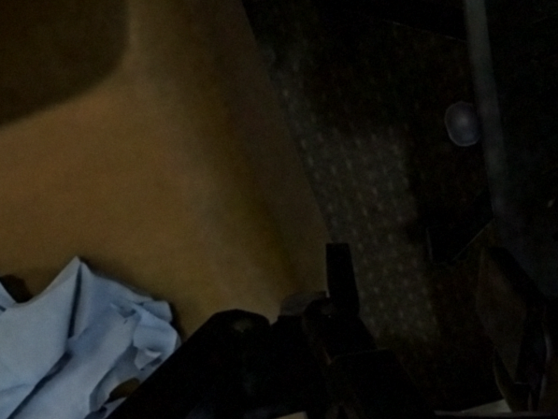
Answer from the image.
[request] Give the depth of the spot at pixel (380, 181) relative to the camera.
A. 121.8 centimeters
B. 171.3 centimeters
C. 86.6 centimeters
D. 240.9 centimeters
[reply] C.
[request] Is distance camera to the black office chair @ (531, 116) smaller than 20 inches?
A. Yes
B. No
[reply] A.
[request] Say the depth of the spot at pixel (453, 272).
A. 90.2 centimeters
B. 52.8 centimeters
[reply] A.
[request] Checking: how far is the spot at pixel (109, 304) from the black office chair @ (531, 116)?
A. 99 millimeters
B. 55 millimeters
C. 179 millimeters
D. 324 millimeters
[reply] D.
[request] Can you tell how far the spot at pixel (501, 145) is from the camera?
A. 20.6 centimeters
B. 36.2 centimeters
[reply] B.
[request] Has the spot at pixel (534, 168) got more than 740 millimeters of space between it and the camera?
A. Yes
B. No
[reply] B.
